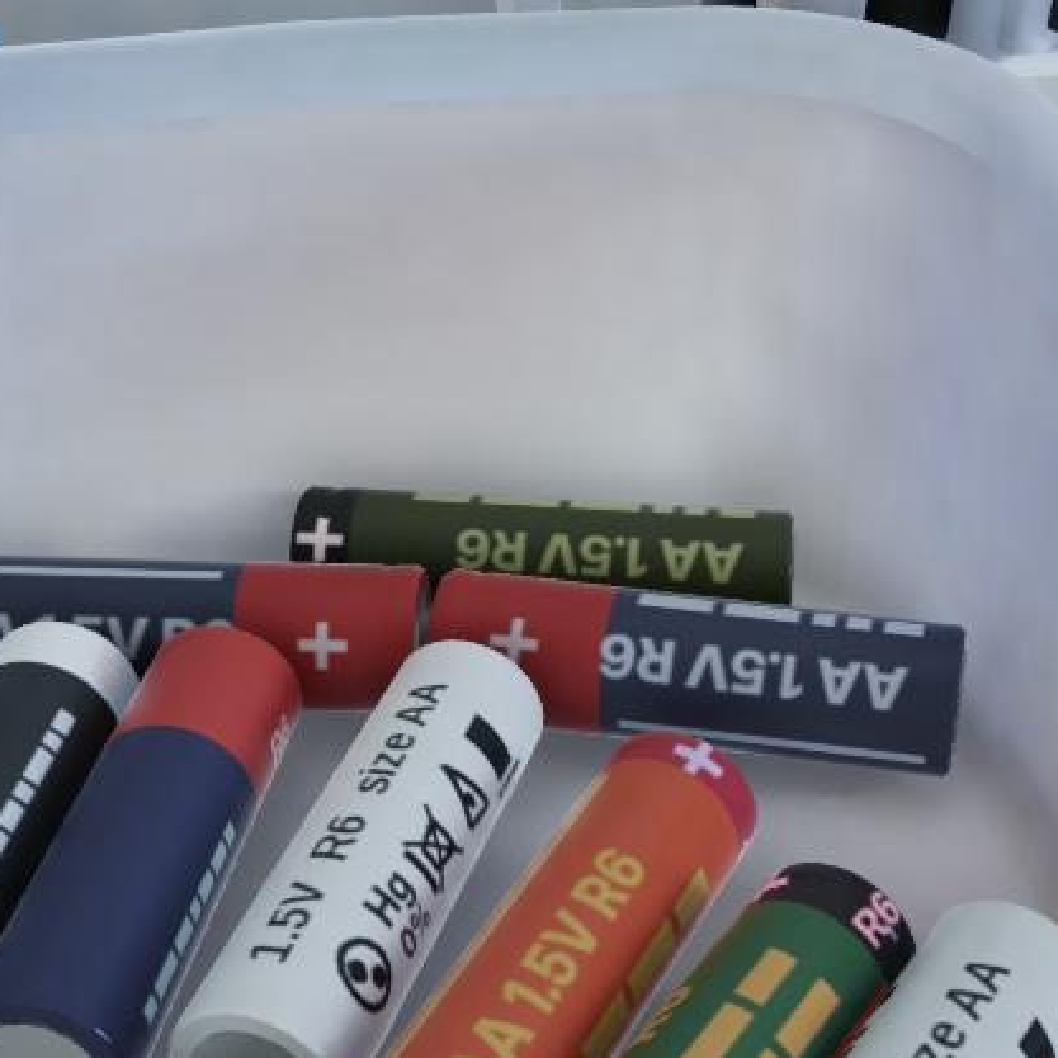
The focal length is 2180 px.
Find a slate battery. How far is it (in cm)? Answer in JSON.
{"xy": [602, 633], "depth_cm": 19.7}
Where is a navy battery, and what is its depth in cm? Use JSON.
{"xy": [125, 853], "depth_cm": 17.0}
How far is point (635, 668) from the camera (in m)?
0.20
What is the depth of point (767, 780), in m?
0.20
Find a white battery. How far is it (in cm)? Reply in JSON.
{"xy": [409, 775], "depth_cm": 17.8}
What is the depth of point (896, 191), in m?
0.21
